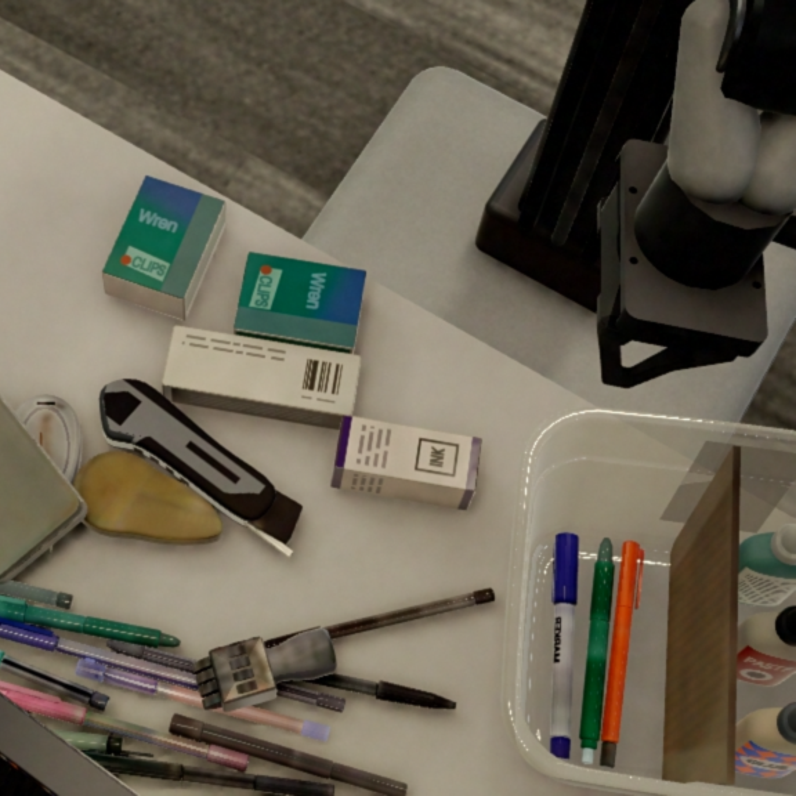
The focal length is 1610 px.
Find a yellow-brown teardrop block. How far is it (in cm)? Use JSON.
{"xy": [178, 513], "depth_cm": 93.3}
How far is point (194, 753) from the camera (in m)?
0.886
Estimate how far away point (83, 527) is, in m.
0.944
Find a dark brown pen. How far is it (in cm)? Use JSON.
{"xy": [328, 769], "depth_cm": 88.1}
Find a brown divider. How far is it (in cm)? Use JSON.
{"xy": [719, 514], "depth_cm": 84.9}
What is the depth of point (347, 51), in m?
1.964
